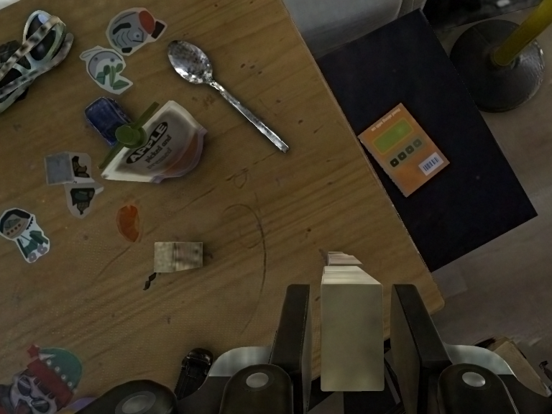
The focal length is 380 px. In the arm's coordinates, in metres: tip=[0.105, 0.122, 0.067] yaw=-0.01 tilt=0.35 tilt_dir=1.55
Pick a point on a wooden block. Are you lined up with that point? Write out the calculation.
Wooden block: pixel (169, 263)
Going straight down, the gripper lands at: (345, 291)
Offset right in the picture ≈ -0.140 m
Offset up in the picture ≈ 0.003 m
Picture right, in the arm's axes = (cos(yaw), sin(yaw)) = (cos(-0.01), sin(-0.01)) = (1.000, -0.010)
Picture up, in the arm's axes = (-sin(yaw), cos(yaw)) = (0.010, 1.000)
Move = offset right * picture right + offset up * picture up = -0.140 * (1.000, -0.010) + 0.003 * (0.010, 1.000) = (-0.140, 0.004) m
New position = tip + move = (0.105, 0.122) + (-0.140, 0.004) = (-0.035, 0.126) m
Length of the move = sqrt((-0.140)^2 + 0.004^2) = 0.140 m
Lined up (within 0.02 m)? 0.140 >= 0.02, so no
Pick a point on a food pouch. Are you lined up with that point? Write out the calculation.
Food pouch: pixel (167, 152)
Going straight down, the gripper lands at: (345, 291)
Offset right in the picture ≈ -0.149 m
Offset up in the picture ≈ 0.099 m
Picture right, in the arm's axes = (cos(yaw), sin(yaw)) = (cos(-0.01), sin(-0.01)) = (1.000, -0.010)
Picture up, in the arm's axes = (-sin(yaw), cos(yaw)) = (0.010, 1.000)
Move = offset right * picture right + offset up * picture up = -0.149 * (1.000, -0.010) + 0.099 * (0.010, 1.000) = (-0.148, 0.100) m
New position = tip + move = (0.105, 0.122) + (-0.148, 0.100) = (-0.043, 0.222) m
Length of the move = sqrt((-0.148)^2 + 0.100^2) = 0.179 m
Lined up (within 0.02 m)? 0.179 >= 0.02, so no
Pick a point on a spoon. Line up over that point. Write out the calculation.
Spoon: pixel (200, 69)
Going straight down, the gripper lands at: (345, 291)
Offset right in the picture ≈ -0.146 m
Offset up in the picture ≈ 0.205 m
Picture right, in the arm's axes = (cos(yaw), sin(yaw)) = (cos(-0.01), sin(-0.01)) = (1.000, -0.010)
Picture up, in the arm's axes = (-sin(yaw), cos(yaw)) = (0.010, 1.000)
Move = offset right * picture right + offset up * picture up = -0.146 * (1.000, -0.010) + 0.205 * (0.010, 1.000) = (-0.144, 0.206) m
New position = tip + move = (0.105, 0.122) + (-0.144, 0.206) = (-0.039, 0.328) m
Length of the move = sqrt((-0.144)^2 + 0.206^2) = 0.251 m
Lined up to begin with (within 0.02 m)? 0.251 >= 0.02, so no
